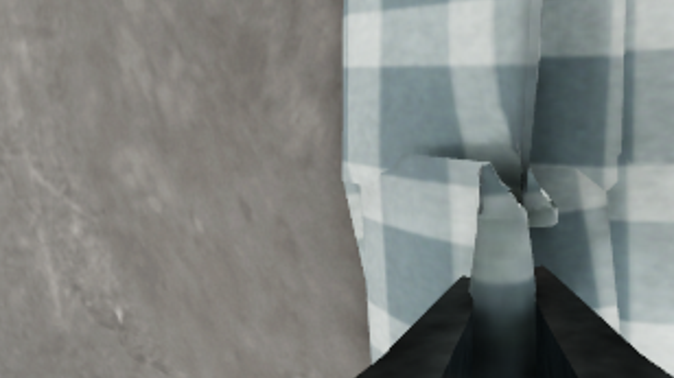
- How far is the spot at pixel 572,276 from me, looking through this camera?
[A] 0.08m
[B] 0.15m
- B
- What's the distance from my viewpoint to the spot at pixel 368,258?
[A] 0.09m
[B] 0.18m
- B
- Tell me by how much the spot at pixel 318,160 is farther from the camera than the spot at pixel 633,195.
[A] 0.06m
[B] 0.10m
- A
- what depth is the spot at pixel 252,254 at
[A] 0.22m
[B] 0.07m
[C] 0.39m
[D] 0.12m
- A
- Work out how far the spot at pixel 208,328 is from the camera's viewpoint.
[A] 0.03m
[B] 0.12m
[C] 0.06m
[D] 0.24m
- D
